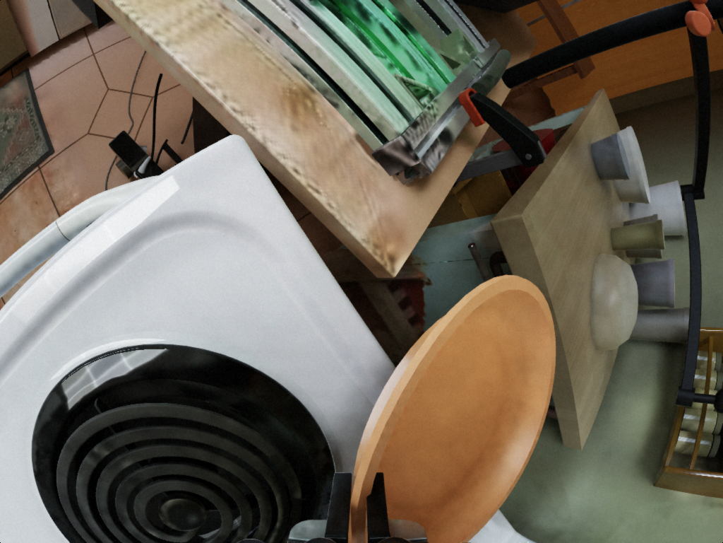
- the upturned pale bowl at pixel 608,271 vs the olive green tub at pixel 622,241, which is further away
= olive green tub
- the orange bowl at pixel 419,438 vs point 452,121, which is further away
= point 452,121
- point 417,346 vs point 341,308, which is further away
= point 341,308
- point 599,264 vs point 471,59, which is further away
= point 599,264
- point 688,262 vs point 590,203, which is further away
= point 688,262
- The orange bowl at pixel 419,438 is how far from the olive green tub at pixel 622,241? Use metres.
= 0.669
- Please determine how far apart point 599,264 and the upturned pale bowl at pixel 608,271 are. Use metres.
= 0.025
